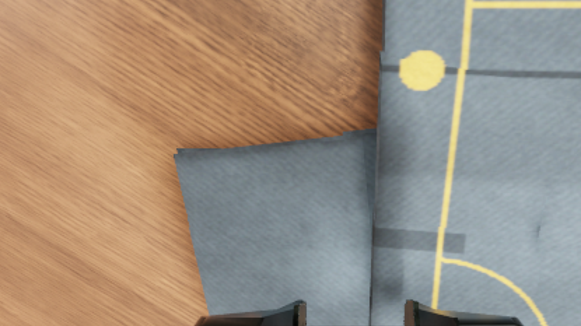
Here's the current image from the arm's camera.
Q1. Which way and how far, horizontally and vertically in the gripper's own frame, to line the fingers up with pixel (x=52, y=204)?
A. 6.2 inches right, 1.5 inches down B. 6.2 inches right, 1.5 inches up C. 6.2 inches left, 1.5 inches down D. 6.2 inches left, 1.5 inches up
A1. D

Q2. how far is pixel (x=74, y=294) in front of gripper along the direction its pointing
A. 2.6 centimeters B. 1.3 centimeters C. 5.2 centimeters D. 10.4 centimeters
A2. C

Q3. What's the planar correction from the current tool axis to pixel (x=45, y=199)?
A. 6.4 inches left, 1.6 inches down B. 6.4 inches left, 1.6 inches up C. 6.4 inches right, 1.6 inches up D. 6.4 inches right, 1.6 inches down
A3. B

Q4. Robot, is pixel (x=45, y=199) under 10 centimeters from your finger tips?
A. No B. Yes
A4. A

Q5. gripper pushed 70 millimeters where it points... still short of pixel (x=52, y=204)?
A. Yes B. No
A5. B

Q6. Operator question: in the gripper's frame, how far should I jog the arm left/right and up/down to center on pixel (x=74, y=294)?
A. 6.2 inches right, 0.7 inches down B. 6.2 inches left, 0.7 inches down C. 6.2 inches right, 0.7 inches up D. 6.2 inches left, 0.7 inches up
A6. B

